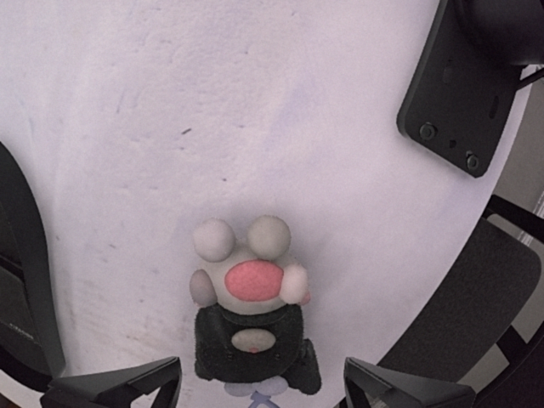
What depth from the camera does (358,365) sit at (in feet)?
0.366

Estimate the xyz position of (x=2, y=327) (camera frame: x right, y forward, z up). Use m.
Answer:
(-0.309, 0.193, -0.142)

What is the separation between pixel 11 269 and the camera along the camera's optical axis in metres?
0.152

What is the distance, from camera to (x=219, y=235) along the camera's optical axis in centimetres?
11.3

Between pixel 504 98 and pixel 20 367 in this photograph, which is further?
pixel 20 367

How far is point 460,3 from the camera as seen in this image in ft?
0.319

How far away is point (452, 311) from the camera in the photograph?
1.457ft

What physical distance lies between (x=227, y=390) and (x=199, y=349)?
0.031 meters

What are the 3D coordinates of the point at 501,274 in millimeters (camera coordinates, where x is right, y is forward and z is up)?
(464, 421, -143)

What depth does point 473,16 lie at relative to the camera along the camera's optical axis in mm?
96

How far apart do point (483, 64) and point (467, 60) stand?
0.013m

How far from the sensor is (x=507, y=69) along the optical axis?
0.349ft

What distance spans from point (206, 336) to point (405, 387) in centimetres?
10.2

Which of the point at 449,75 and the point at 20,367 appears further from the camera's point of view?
the point at 20,367

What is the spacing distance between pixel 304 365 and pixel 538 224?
0.403m

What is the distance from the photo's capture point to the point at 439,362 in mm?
503

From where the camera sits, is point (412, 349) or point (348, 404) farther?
point (412, 349)
